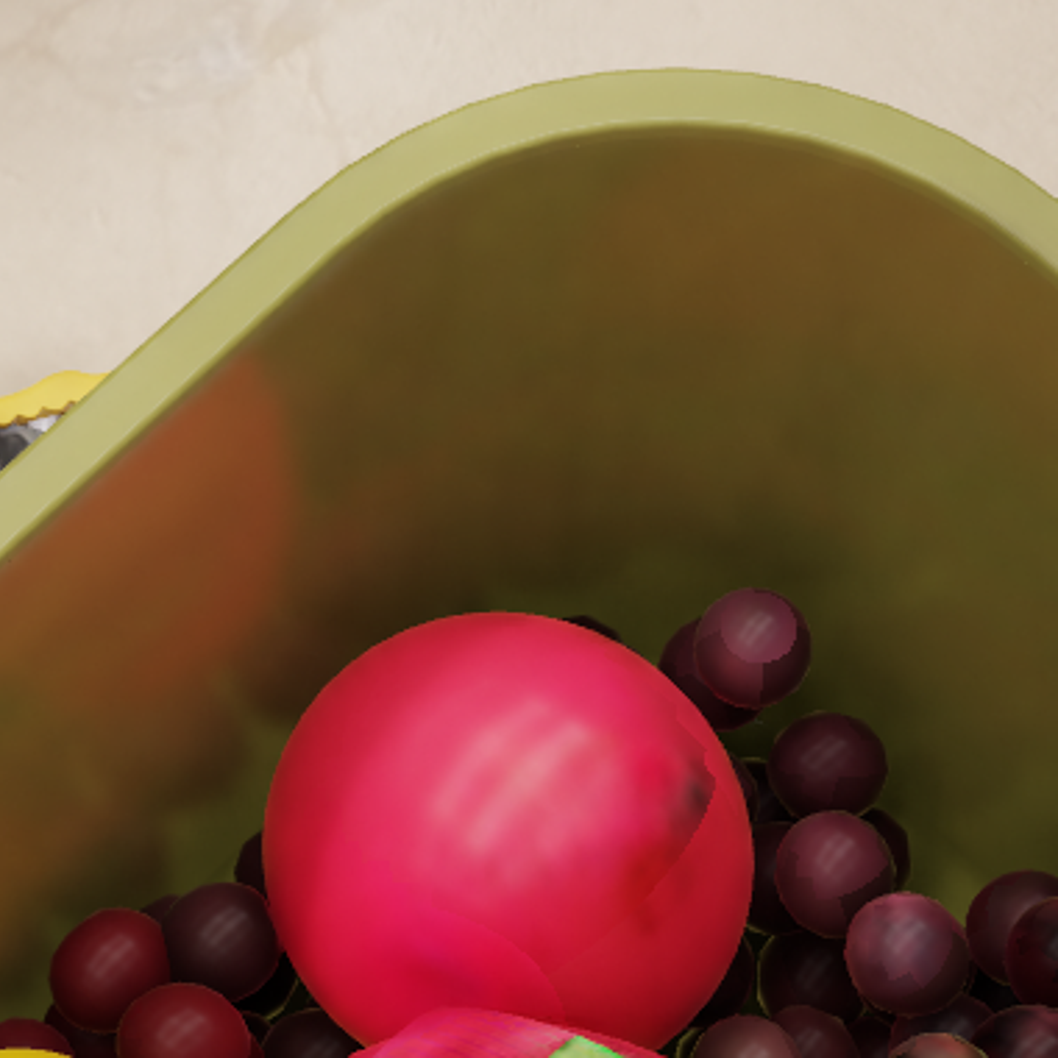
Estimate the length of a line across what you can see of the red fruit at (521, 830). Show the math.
Actual size ≈ 7.2 cm
Edges: (264, 826), (751, 835)
Size in the image = √((751 - 264)² + (835 - 826)²) = 487 px
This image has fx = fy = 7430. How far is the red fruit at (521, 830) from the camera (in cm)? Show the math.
Depth = focal length × actual size / size in the image = 7430 × 7.2 / 487 = 109.8 cm
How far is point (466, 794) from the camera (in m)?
1.076
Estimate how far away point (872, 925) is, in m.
1.096
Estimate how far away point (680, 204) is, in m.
1.062
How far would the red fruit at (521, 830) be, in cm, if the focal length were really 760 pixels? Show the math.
Depth = focal length × actual size / size in the image = 760 × 7.2 / 487 = 11.2 cm
